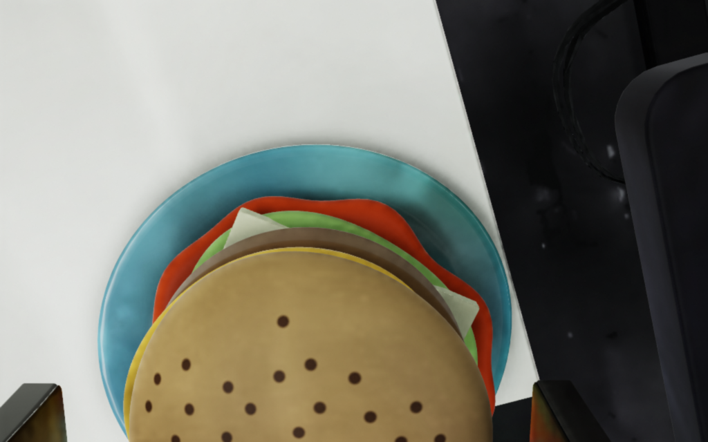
How much farther forward along the gripper's pointing direction is the spot at 296,79 than the fingertips (millimetres)? Use a full sentence.
Answer: The gripper's remaining advance to be level with the spot at 296,79 is 43mm.
How much farther forward along the gripper's pointing direction is the spot at 392,147 than the fingertips (millimetres)? Use a full sentence.
Answer: The gripper's remaining advance to be level with the spot at 392,147 is 43mm.
How much farther forward along the gripper's pointing direction is the spot at 433,108 than the fingertips (millimetres)? Use a full sentence.
Answer: The gripper's remaining advance to be level with the spot at 433,108 is 44mm.
Please state the horizontal and vertical adjustment that aligns the gripper's axis with the spot at 392,147. Answer in millimetres. Use a full sentence.
Answer: The end effector points straight at the spot at 392,147 after shifting 19mm to the right and 47mm up.
Could you tell me how far to the left or right the spot at 296,79 is from the fingers (millimetres)? Use a full sentence.
Answer: The off-center distance of the spot at 296,79 from the gripper centerline is 4mm to the left.
